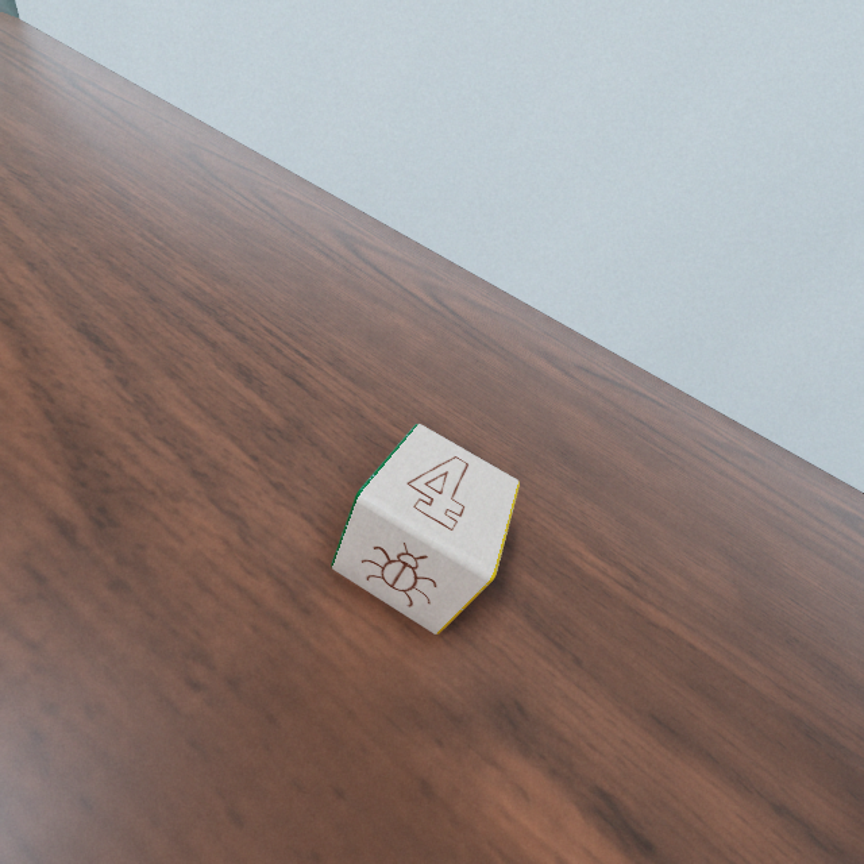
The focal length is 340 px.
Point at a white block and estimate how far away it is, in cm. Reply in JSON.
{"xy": [436, 519], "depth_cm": 6.7}
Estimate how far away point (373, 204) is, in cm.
38.0
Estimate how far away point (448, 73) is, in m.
0.298
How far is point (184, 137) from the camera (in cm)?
35.1
